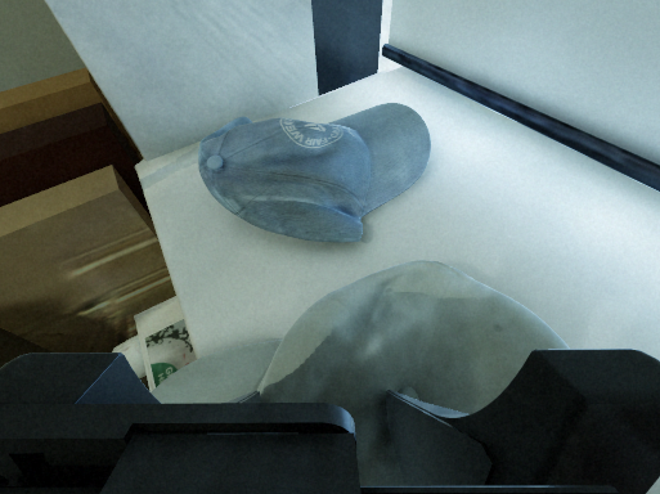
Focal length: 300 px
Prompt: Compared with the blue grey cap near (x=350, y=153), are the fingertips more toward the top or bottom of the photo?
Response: Bottom

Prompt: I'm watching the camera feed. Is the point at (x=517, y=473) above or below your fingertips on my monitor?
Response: Below

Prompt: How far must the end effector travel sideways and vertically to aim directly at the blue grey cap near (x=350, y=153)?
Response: Right 31 mm, then up 96 mm

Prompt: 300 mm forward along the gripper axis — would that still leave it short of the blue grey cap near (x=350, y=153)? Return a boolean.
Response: False

